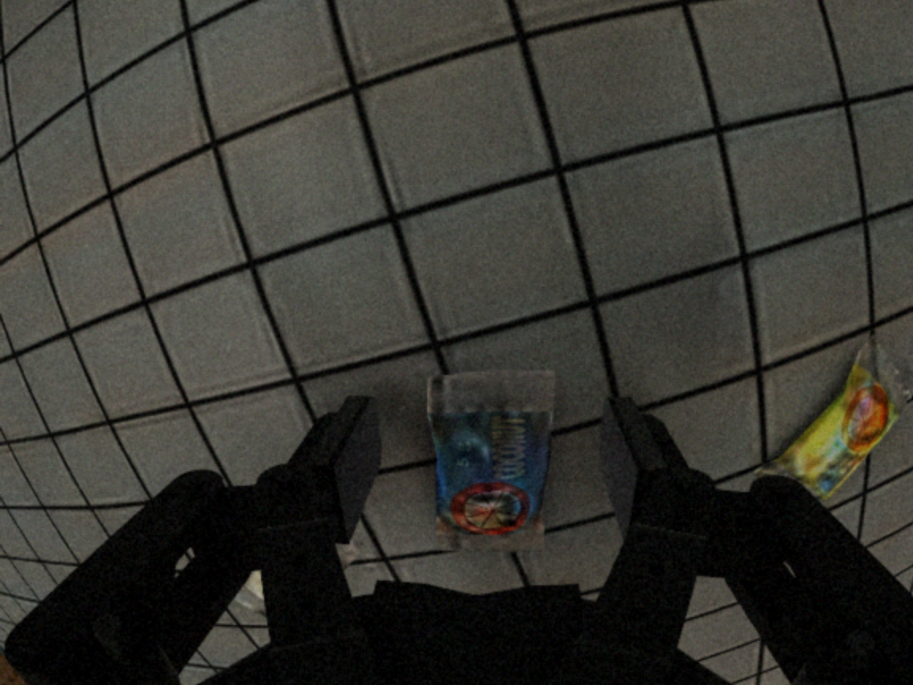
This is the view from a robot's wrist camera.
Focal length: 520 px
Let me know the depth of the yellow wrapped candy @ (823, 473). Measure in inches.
The yellow wrapped candy @ (823, 473) is at a depth of 6.1 inches.

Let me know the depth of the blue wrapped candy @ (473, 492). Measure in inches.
The blue wrapped candy @ (473, 492) is at a depth of 6.0 inches.

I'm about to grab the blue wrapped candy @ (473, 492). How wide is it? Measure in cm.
The blue wrapped candy @ (473, 492) has a width of 3.5 centimetres.

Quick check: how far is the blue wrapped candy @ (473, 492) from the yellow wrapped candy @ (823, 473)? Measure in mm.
As the crow flies, the blue wrapped candy @ (473, 492) to the yellow wrapped candy @ (823, 473) is 125 millimetres.

